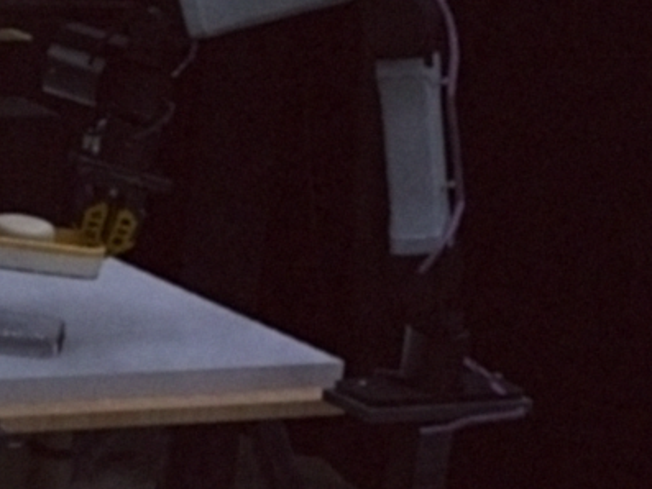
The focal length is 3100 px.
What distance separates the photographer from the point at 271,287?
15.667 ft

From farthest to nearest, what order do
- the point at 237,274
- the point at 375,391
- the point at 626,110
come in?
the point at 237,274 > the point at 626,110 > the point at 375,391

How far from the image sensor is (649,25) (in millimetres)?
4012

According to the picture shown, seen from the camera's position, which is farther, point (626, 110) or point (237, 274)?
point (237, 274)

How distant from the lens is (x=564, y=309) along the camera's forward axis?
4214 millimetres

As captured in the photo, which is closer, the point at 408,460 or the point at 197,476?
the point at 408,460

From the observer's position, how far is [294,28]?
15.207 feet

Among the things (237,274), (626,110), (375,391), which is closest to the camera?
(375,391)

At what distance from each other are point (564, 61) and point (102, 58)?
1166 millimetres

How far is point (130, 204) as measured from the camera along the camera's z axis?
3.12 meters

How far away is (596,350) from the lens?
416.7 centimetres

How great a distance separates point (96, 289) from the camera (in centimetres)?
343.9

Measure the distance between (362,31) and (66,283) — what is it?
119.0cm

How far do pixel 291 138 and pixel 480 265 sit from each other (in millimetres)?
498

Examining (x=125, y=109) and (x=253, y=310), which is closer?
(x=125, y=109)

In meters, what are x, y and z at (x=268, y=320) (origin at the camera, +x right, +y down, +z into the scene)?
(-0.089, 0.118, 4.792)

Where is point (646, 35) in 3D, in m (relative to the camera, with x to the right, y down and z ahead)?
(0.417, -0.272, 4.019)

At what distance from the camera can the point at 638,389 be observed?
4.12 metres

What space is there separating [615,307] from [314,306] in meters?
0.75

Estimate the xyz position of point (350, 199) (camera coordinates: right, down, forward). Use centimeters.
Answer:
(3.7, -6.7, 460.8)

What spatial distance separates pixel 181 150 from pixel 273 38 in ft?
0.96

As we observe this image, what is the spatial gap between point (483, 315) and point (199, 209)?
0.51 meters

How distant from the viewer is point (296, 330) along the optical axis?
15.625 ft
